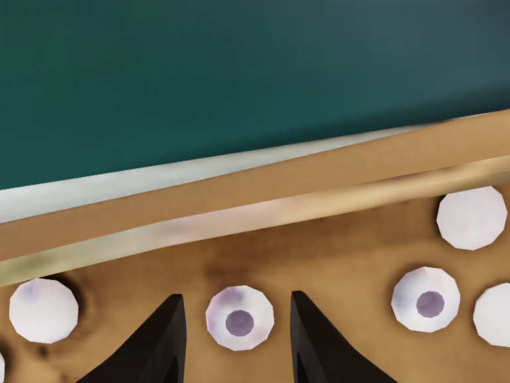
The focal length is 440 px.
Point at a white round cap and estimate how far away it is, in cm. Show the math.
Pixel: (250, 308)
Endpoints: (212, 336), (267, 299)
Size in the image = √((267 − 212)² + (336 − 299)²) = 66 px
Real size ≈ 1.8 cm
Depth = focal length × real size / size in the image = 440 × 1.8 / 66 = 12.0 cm
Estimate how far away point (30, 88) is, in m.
0.129
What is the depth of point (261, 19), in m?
0.127
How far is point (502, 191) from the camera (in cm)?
12.4
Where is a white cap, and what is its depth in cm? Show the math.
Pixel: (466, 215)
Endpoints: (438, 226), (507, 213)
Size in the image = √((507 − 438)² + (226 − 213)²) = 70 px
Real size ≈ 1.8 cm
Depth = focal length × real size / size in the image = 440 × 1.8 / 70 = 11.3 cm
